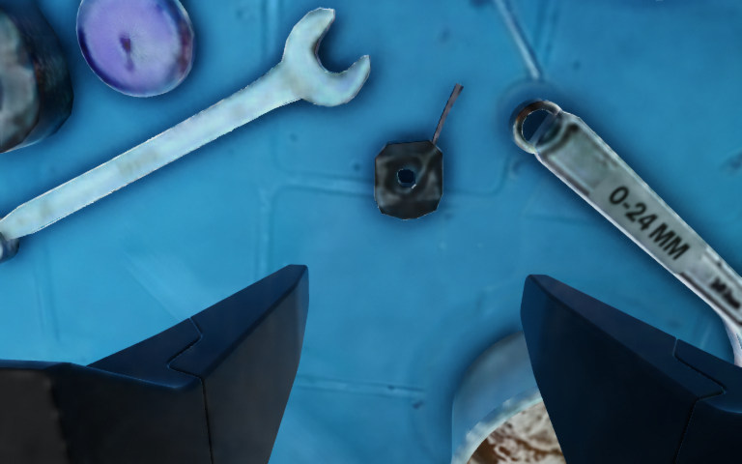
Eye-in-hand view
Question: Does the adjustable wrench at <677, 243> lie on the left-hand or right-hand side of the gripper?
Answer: right

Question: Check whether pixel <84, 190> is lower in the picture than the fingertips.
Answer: no

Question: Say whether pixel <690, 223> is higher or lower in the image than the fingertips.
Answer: higher

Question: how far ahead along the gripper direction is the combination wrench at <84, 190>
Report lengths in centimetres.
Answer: 8.4 centimeters

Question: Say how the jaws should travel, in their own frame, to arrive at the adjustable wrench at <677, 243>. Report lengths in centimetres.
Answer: right 10.3 centimeters, down 2.1 centimeters, forward 7.9 centimeters

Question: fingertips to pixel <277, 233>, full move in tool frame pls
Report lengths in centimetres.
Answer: left 5.0 centimeters, down 2.4 centimeters, forward 9.1 centimeters

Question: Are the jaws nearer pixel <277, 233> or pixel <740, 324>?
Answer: pixel <277, 233>

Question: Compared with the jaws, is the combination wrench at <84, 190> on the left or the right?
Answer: left

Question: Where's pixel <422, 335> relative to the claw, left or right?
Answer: right

